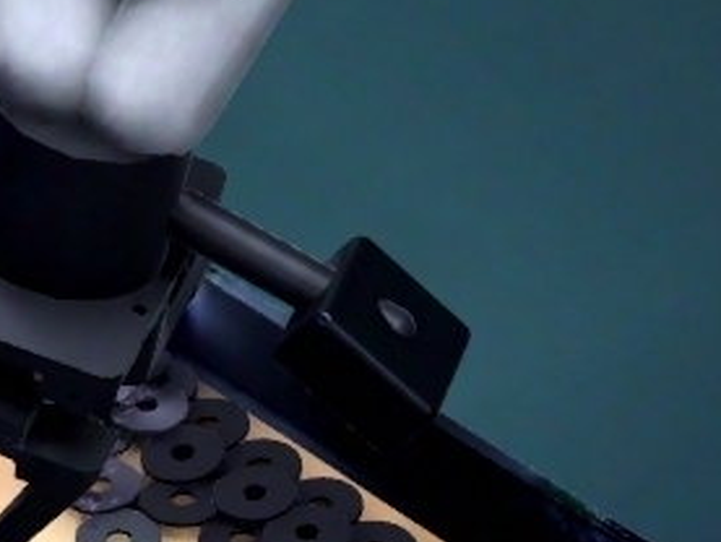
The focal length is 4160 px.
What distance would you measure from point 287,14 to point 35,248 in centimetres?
181.7

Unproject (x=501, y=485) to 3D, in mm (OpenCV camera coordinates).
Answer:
(46, 70, 1366)

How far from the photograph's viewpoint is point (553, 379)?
257.3 centimetres

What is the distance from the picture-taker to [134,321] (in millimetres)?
1063

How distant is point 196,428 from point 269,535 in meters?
0.060

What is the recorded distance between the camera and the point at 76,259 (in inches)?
41.57

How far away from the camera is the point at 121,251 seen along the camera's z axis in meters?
1.059

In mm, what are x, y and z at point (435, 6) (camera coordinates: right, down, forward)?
(52, -182, 2869)

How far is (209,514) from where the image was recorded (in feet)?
4.559

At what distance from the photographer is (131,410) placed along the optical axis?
1.424 metres

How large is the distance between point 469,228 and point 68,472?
1635 mm

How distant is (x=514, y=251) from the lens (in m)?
2.667

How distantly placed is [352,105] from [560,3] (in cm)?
18.3

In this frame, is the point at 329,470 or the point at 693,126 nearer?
the point at 329,470

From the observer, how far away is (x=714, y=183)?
8.922ft

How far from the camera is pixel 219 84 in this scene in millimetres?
1042

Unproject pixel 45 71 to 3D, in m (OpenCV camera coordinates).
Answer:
(-0.079, -0.050, 1.036)

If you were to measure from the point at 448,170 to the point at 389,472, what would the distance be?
133.2cm

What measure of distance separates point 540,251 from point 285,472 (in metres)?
1.274
